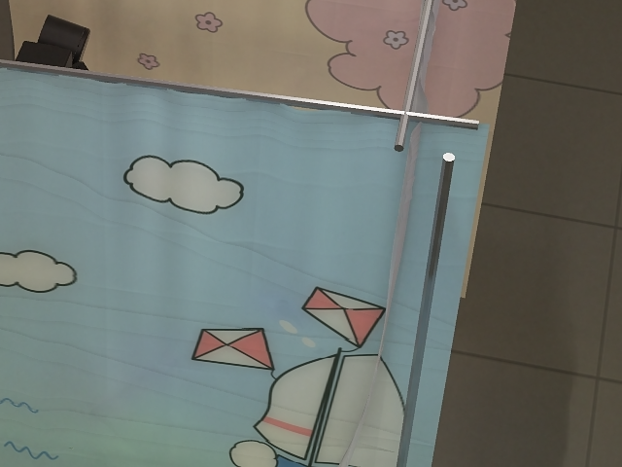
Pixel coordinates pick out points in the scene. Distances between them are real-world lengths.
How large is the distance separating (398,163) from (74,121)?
60.6cm

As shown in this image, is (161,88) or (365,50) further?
(365,50)

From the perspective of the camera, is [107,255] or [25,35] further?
[25,35]

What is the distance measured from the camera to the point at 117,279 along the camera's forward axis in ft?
13.51

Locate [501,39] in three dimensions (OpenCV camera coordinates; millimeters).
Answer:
(448, -457, 4864)

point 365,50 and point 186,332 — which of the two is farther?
point 365,50

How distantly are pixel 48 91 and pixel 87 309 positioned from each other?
58.6cm

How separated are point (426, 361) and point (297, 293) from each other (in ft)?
1.05

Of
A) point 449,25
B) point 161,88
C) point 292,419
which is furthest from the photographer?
point 449,25

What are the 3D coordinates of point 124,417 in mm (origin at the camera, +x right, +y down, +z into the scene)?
(-399, 395, 4429)

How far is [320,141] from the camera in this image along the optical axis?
3.77 metres

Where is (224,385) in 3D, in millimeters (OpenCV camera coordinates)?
(-179, 317, 4308)

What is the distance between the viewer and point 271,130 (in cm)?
378.2

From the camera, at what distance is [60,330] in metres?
4.25

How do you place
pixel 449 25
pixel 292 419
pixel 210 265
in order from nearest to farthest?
pixel 210 265
pixel 292 419
pixel 449 25

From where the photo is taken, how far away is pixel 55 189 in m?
3.96

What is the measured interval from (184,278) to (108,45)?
112.9 cm

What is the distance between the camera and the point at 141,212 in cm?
397.8

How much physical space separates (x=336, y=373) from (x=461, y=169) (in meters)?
0.64

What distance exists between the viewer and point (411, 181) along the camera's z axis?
150.20 inches

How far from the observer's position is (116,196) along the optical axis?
12.916ft

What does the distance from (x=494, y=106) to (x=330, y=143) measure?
1.32 metres

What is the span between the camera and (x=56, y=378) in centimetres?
436.6
